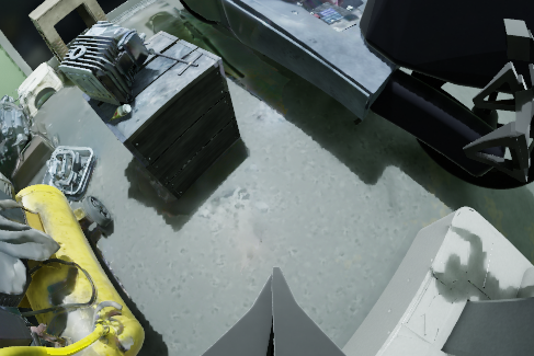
<question>The spot at (524, 55) — left of the gripper or not?</question>
<answer>no</answer>
<question>Teleop check — nudging the hand 20 cm forward, would it still be short of the spot at (524, 55)?</question>
<answer>no</answer>
<question>By how much should the gripper move forward to bring its tips level with the spot at (489, 344), in centimetres?</question>
<answer>5.6 cm</answer>
